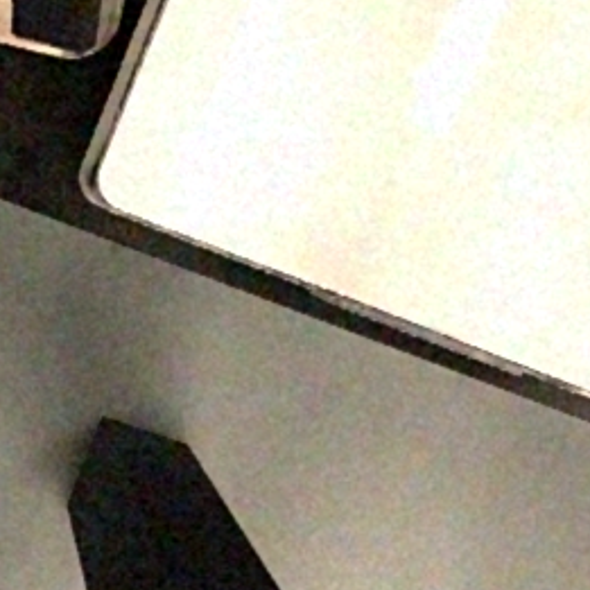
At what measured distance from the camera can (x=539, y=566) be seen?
5.785 ft

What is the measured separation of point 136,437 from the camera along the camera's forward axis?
1443mm

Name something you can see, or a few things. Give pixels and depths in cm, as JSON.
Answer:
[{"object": "white scale", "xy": [288, 87], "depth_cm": 54.8}]

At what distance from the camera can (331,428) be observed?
1.600 meters

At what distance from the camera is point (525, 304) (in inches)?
24.40

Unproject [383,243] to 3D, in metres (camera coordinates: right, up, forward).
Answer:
(0.050, 0.031, 0.583)

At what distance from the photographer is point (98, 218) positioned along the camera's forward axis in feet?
2.035

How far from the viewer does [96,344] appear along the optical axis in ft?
4.778

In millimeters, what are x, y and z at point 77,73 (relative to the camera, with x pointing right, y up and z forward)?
(-137, 139, 599)

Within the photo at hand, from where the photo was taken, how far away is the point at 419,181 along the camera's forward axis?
58.4 cm

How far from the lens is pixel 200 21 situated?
0.525 metres

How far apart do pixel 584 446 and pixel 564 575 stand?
0.216 metres
